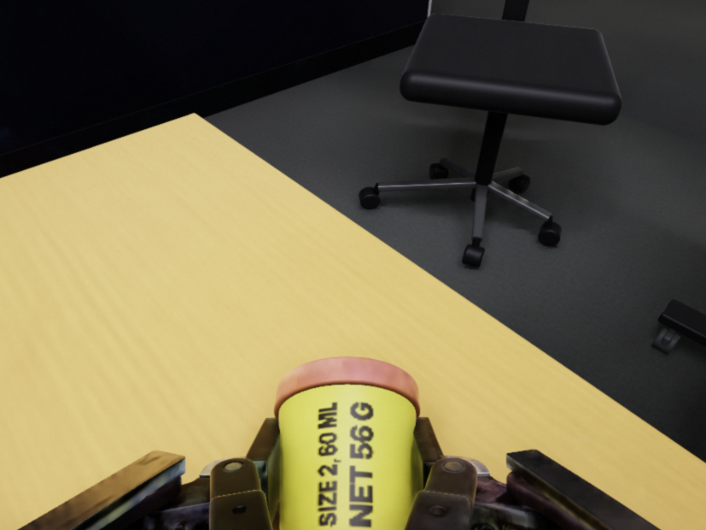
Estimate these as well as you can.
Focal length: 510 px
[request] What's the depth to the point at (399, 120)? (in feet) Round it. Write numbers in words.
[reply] Six feet
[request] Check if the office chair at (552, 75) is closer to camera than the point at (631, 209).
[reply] Yes
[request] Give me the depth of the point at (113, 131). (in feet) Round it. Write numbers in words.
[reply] Six feet
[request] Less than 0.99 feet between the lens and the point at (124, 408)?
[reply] Yes
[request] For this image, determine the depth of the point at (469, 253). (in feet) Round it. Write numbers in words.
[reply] Four feet
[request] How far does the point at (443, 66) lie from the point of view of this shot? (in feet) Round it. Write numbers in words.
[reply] Four feet
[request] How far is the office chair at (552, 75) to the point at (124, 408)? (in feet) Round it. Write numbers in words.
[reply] Four feet
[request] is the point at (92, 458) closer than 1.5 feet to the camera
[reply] Yes
